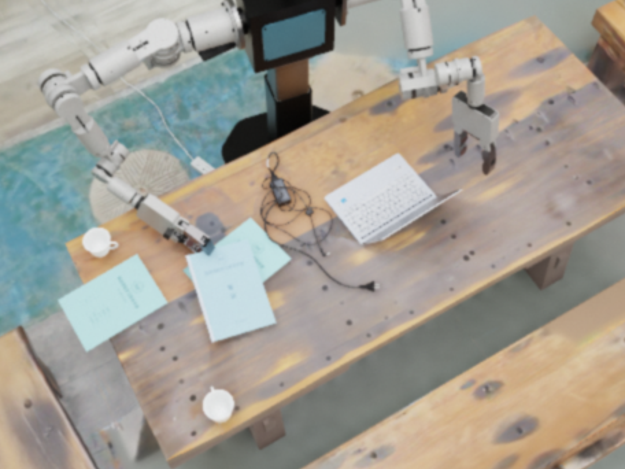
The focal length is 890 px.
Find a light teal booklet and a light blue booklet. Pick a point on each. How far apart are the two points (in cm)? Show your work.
Light teal booklet: pixel (93, 313), depth ~ 284.2 cm
Light blue booklet: pixel (215, 285), depth ~ 282.8 cm
Gap in the image plane ~ 40.1 cm
Depth gap = 284.2 - 282.8 = 1.4 cm
Distance = sqrt(gap in the image plane**2 + depth gap**2) = sqrt(40.1**2 + 1.4**2) = 40.1 cm
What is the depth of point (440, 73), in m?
2.587
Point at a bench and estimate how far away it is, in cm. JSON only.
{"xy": [458, 457], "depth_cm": 285.3}
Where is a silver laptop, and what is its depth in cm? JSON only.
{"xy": [378, 210], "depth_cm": 299.8}
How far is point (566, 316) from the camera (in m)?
3.097
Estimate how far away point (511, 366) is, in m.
3.006
